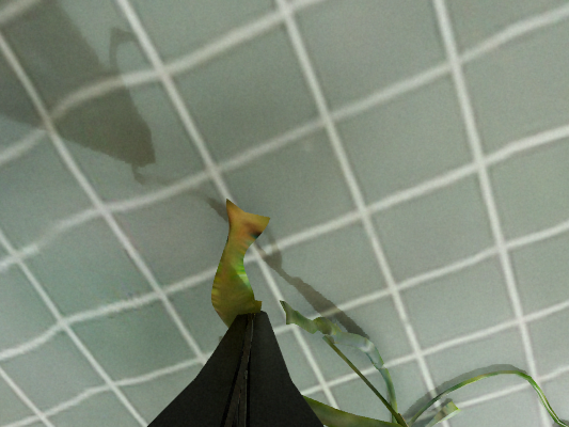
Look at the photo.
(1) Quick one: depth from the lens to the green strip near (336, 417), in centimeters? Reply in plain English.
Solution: Seen from the camera, the green strip near (336, 417) lies at a depth of 9.9 centimeters.
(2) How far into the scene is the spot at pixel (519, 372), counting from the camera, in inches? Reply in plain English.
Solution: The camera is separated from the spot at pixel (519, 372) by 6.5 inches.
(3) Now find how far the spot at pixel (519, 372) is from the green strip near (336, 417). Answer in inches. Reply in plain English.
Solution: The direct distance between the green strip near (336, 417) and the spot at pixel (519, 372) works out to 4.7 inches.
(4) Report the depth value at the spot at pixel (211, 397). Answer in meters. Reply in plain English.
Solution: The camera sees the spot at pixel (211, 397) at a depth of 0.055 meters.
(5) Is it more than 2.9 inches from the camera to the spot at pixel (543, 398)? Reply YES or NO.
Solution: YES.
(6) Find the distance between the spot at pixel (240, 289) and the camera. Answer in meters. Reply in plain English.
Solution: The camera is separated from the spot at pixel (240, 289) by 0.091 meters.
